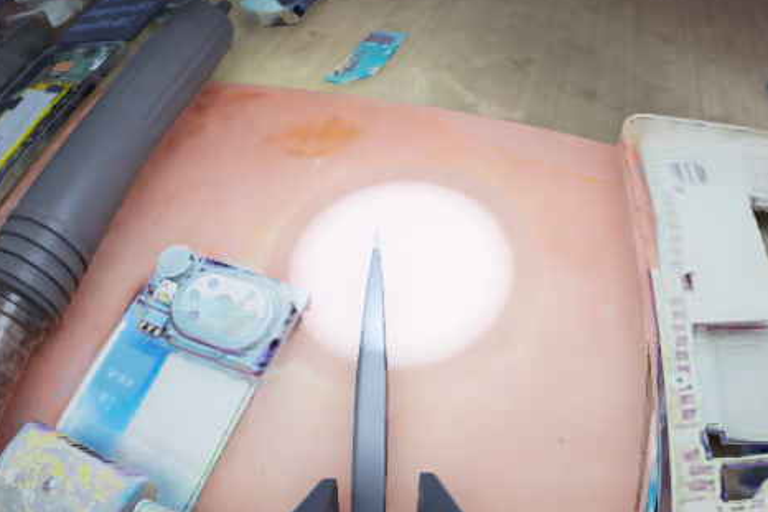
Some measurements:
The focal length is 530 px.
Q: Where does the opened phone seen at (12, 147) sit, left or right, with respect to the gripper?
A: I'm going with left.
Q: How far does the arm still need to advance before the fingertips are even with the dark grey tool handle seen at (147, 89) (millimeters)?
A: That'd be 96 millimeters.
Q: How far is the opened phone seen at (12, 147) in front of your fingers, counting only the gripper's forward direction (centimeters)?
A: 12.2 centimeters more.
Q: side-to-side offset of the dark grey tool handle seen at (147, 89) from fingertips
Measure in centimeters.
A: 8.4 centimeters to the left, more or less.
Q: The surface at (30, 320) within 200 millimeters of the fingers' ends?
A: yes
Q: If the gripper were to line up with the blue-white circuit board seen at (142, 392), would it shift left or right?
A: Easy: left.
